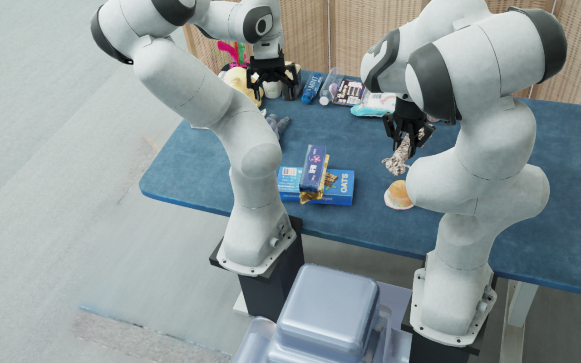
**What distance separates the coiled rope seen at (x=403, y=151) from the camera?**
4.5 feet.

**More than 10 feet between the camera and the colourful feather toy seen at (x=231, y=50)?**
Nope.

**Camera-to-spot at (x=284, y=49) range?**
8.2 feet.

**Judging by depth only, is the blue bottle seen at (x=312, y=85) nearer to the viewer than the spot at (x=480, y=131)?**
Nope.

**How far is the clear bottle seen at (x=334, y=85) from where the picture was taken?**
6.0 feet.

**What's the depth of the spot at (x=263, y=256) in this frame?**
4.5 feet.

